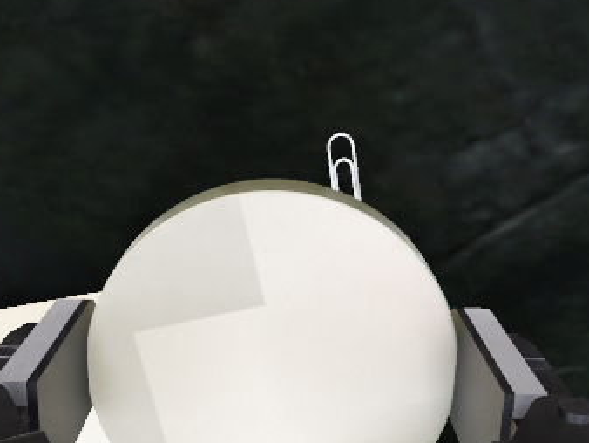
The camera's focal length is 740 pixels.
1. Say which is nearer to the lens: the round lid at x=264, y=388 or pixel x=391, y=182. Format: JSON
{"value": "round lid at x=264, y=388"}
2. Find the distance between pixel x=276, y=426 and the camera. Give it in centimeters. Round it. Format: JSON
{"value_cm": 15}
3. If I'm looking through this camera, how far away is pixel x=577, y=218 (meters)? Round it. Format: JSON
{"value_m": 0.21}
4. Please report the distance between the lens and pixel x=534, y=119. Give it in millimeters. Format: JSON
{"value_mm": 203}
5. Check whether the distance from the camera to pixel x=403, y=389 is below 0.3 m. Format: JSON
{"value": true}
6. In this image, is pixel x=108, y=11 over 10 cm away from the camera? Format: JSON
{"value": true}
